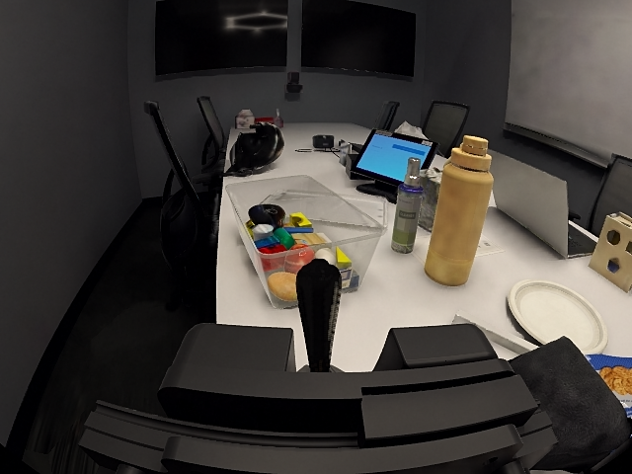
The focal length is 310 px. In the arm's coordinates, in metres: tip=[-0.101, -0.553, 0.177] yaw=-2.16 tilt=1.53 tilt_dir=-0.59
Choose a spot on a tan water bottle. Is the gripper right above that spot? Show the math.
Tan water bottle: pixel (458, 206)
Where the gripper would land: (313, 472)
Error right in the image ≈ 0.229 m
Error up in the image ≈ 0.312 m
Image right, in the arm's axes = (cos(yaw), sin(yaw)) = (cos(-2.16), sin(-2.16)) = (-0.556, -0.831)
Image up, in the arm's axes = (-sin(yaw), cos(yaw)) = (0.831, -0.556)
Move = error right × image right + error up × image up = 0.229 × (-0.556, -0.831) + 0.312 × (0.831, -0.556) = (0.132, -0.364) m
Target = tip + move = (-0.101, -0.553) + (0.132, -0.364) = (0.031, -0.917) m
Length of the move = √(0.132² + (-0.364)²) = 0.387 m
Lined up (within 0.02 m)? 0.387 ≥ 0.02, so no
